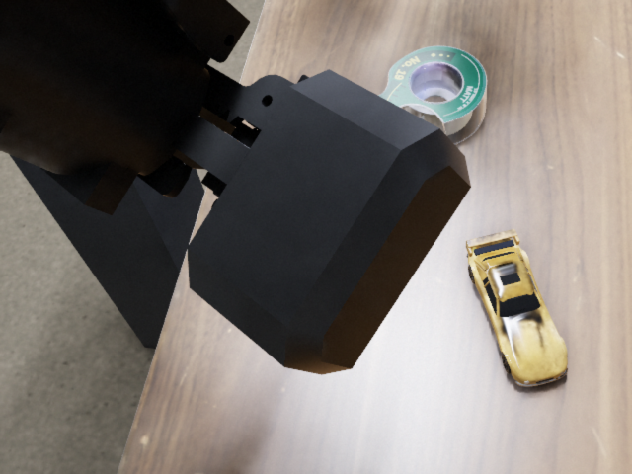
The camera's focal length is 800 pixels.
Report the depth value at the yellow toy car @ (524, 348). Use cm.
about 36.9 centimetres

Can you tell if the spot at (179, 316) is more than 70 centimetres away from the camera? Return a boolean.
false

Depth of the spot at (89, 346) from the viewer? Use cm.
about 138.7 centimetres

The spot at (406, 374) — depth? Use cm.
about 38.1 centimetres

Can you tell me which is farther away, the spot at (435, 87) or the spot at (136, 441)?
the spot at (435, 87)

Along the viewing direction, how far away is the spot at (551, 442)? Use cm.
about 35.7 centimetres

